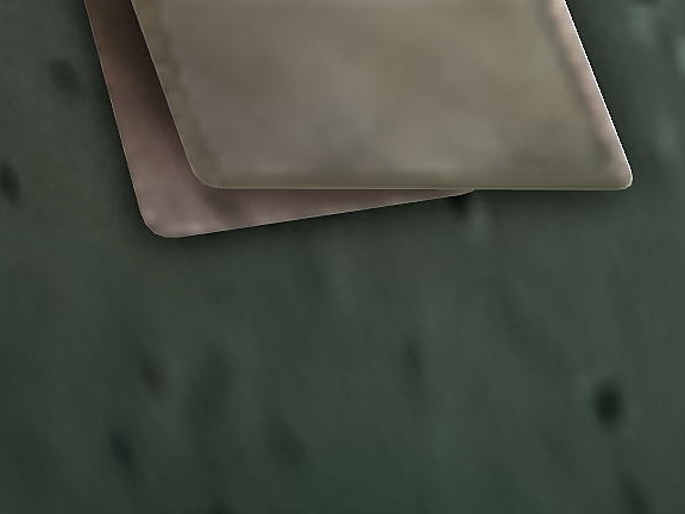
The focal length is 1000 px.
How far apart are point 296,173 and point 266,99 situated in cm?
1.6

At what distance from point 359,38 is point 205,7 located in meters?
0.031

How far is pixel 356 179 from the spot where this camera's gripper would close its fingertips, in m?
0.136

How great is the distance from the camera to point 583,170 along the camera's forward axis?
208mm

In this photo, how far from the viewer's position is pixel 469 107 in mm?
204

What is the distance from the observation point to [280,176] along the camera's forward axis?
0.203 m

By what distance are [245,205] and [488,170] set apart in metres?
0.053

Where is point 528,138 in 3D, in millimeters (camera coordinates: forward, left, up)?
(206, -38, 24)

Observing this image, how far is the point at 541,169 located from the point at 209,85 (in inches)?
2.75

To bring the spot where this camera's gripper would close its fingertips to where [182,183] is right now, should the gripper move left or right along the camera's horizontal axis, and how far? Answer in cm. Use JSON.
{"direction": "left", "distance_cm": 3.4}

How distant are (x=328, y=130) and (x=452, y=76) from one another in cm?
2.7

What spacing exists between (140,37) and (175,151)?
25 millimetres

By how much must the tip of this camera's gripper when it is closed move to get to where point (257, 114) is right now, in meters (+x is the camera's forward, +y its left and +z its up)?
(0.130, 0.017, 0.036)

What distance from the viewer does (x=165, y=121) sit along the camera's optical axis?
215mm

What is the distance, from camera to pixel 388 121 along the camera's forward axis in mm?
203

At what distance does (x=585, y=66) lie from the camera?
20.6 cm

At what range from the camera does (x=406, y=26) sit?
20.1cm

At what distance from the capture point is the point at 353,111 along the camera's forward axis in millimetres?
202

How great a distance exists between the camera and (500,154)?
0.676 ft

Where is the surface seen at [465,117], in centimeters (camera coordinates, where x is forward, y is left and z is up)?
(20.4, -2.5, 2.9)

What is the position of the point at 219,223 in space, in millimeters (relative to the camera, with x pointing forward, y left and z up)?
(218, 27, 7)
